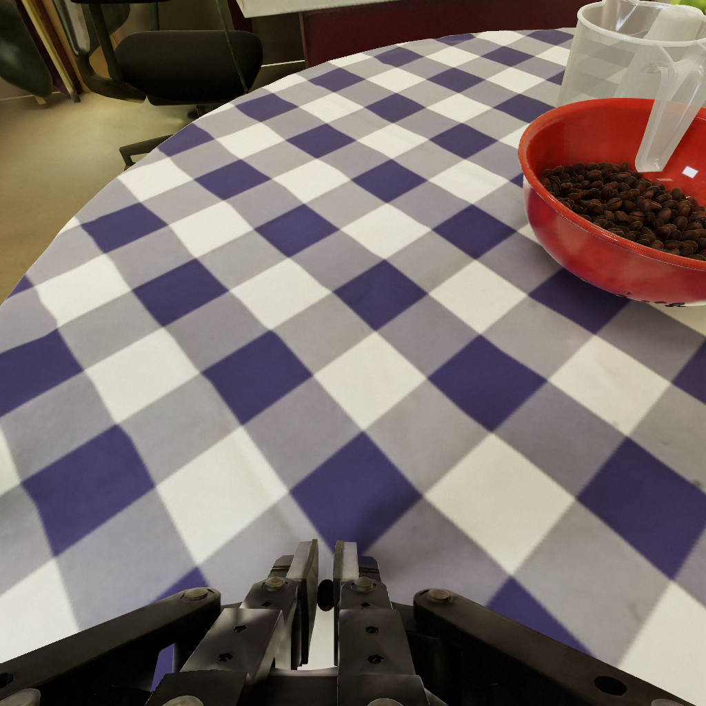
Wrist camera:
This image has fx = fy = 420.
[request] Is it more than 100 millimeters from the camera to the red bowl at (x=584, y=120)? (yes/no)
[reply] yes
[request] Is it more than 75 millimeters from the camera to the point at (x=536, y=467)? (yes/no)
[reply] yes
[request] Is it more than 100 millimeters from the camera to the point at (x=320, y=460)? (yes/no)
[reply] yes
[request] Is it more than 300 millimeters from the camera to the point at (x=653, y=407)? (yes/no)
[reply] no
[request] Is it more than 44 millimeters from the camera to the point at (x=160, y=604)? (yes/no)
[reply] yes
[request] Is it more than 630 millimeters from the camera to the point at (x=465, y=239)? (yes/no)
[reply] no
